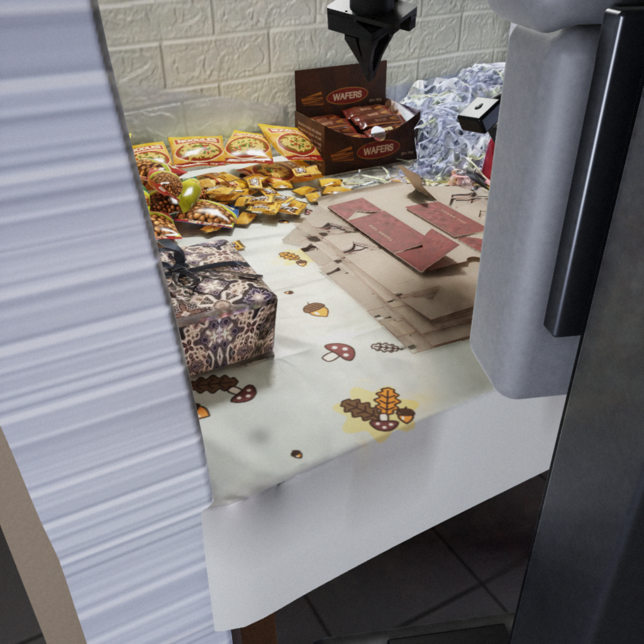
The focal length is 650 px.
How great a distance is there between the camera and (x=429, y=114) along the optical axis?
1319 mm

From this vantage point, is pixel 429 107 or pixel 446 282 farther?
pixel 429 107

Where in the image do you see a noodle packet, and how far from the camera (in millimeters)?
(239, 152), 1221 millimeters

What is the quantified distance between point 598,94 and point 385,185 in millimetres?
814

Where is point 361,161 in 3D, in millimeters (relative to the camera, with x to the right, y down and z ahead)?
(78, -319, 1299)

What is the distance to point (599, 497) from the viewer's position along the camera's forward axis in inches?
17.77

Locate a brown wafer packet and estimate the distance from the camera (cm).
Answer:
(390, 119), 133.5 cm

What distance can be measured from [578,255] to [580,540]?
0.210 meters

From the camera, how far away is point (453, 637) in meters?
1.059

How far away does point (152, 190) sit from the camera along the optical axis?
1.120m

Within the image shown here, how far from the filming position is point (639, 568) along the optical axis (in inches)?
17.47

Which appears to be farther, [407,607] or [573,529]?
[407,607]

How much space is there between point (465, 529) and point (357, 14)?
3.688 ft

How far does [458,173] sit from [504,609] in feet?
2.851

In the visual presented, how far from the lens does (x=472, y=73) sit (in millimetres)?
1456

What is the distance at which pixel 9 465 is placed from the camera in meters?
0.471

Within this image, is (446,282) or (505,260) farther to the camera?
(446,282)

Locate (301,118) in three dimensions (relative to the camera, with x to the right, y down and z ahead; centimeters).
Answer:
(-4.1, -40.4, 130.1)

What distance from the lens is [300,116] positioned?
130.3 cm
